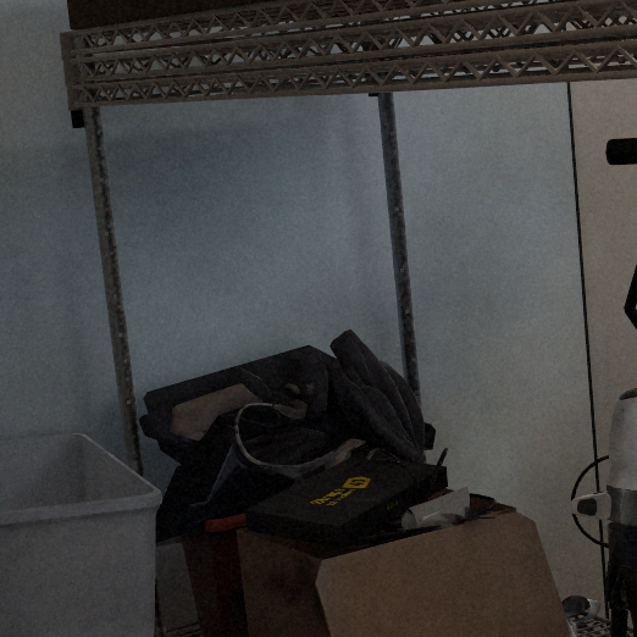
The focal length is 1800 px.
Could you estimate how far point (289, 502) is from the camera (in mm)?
2415

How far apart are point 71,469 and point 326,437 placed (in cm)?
38.5

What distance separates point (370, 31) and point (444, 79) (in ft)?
0.48

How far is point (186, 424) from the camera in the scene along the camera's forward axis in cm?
259.7

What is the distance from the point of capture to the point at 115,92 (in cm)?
246.9

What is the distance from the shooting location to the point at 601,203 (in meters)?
3.21

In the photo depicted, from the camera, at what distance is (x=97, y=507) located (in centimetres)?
231.7

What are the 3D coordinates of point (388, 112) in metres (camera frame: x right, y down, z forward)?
(0.111, -0.323, 2.855)

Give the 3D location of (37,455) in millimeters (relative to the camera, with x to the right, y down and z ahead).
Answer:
(-418, 205, 2691)

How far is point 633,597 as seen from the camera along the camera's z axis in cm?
232.8

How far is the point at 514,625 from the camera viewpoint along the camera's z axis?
2.39 metres

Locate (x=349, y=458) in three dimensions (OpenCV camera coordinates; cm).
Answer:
(4.4, 20.1, 257.6)

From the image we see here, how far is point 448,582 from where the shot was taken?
93.18 inches

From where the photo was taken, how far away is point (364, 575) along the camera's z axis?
2305mm
